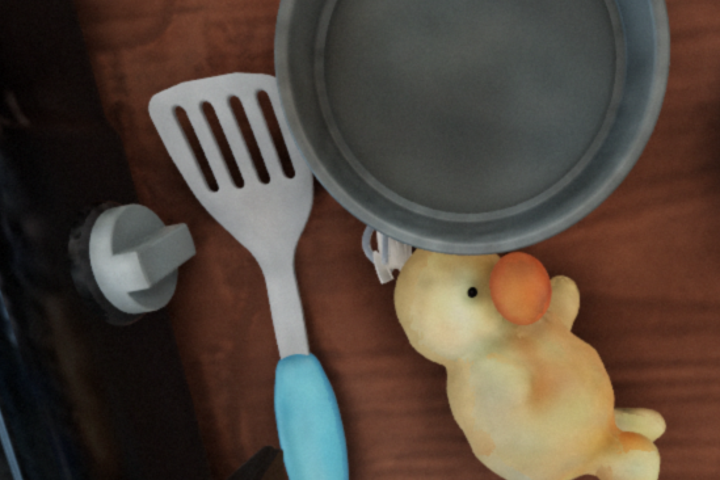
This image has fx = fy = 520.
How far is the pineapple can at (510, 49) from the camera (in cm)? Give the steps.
Real span ≈ 6.5 cm
Endpoints: (274, 49), (669, 49)
Apparent span = 669 - 274 = 395 px
Distance from the camera = focal length × real span / apparent span = 520 × 6.5 / 395 = 8.6 cm
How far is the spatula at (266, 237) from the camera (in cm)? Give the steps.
Real span ≈ 10.7 cm
Endpoints: (205, 78), (347, 450)
Apparent span = √((347 - 205)² + (450 - 78)²) = 398 px
Distance from the camera = focal length × real span / apparent span = 520 × 10.7 / 398 = 14.0 cm
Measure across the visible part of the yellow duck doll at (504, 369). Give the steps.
Real span ≈ 3.9 cm
Endpoints: (449, 405), (571, 326)
Apparent span = √((571 - 449)² + (405 - 326)²) = 145 px
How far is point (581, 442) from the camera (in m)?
0.118
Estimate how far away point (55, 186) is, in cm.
11.6
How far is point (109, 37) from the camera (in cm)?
14.0
